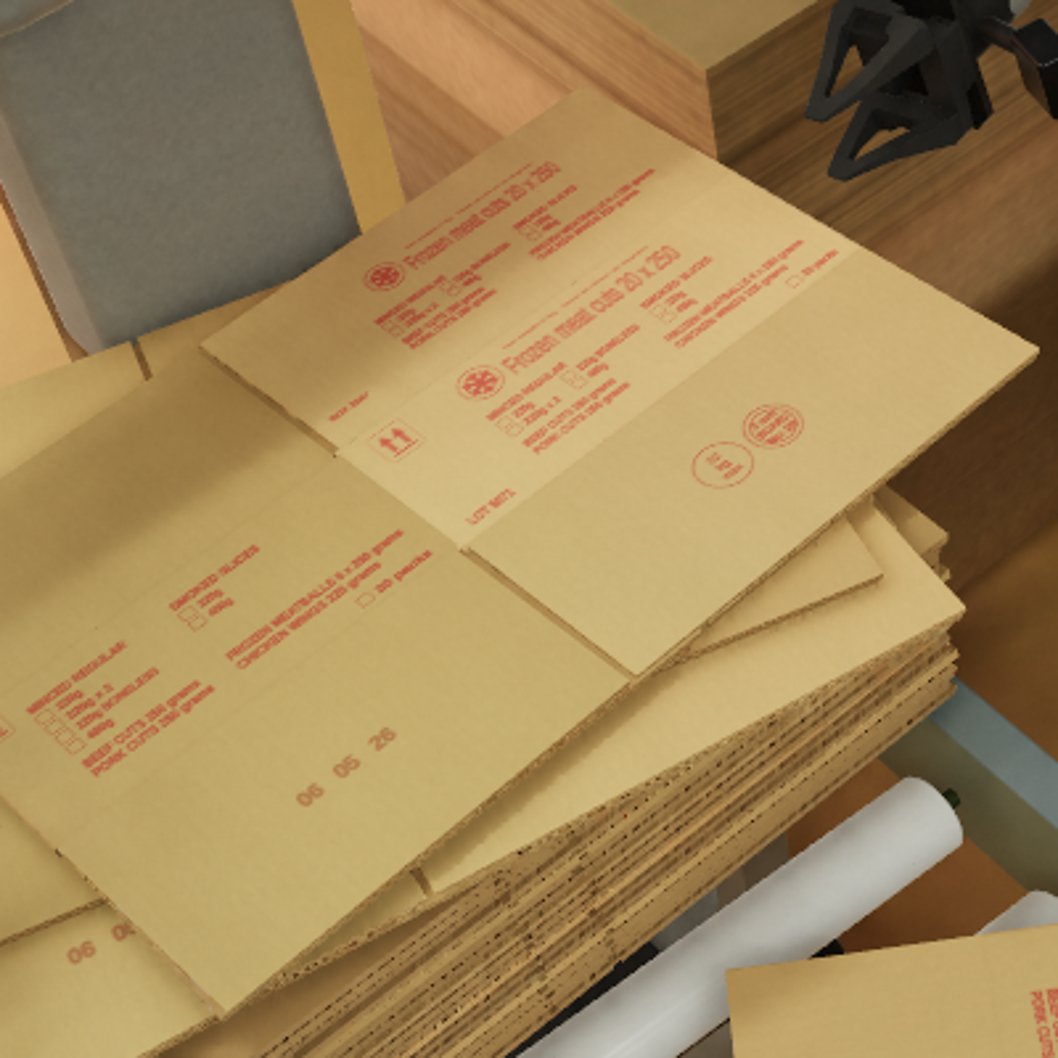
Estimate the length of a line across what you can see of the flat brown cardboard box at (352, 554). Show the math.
True span ~ 52.7 cm
Opposite edges: (23, 820), (787, 203)
Apparent span = sqrt((787 - 23)**2 + (820 - 203)**2) = 982 px
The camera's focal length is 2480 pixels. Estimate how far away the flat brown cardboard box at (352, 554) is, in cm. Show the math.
Depth = focal length * true span / apparent span = 2480 * 52.7 / 982 = 133.1 cm
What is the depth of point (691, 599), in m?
1.207
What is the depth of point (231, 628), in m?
1.221
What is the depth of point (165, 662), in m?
1.209
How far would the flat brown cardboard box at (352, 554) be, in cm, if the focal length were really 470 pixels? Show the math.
Depth = focal length * true span / apparent span = 470 * 52.7 / 982 = 25.2 cm
